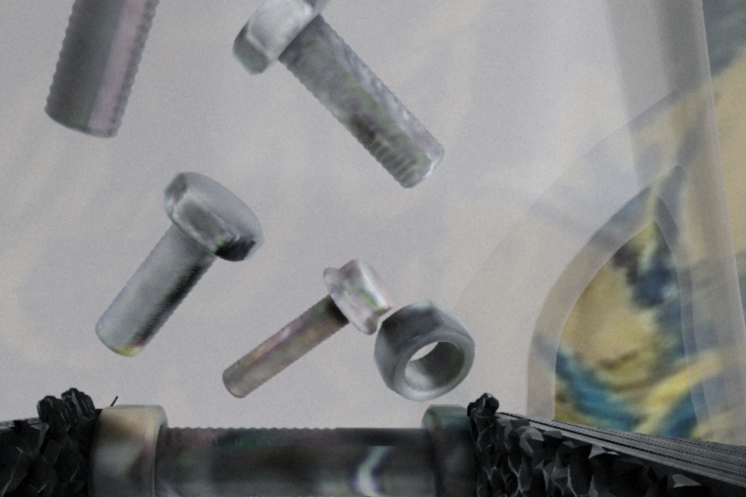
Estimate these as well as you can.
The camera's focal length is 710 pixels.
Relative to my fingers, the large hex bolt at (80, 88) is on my left.
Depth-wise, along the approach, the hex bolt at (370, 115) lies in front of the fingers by one inch.
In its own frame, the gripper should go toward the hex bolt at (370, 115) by zero inches to the right and two inches up.
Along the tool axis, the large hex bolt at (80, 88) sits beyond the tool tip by one inch.
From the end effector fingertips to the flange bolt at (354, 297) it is one inch.
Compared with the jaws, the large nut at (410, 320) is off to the right.
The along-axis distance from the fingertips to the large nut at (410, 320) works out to one inch.
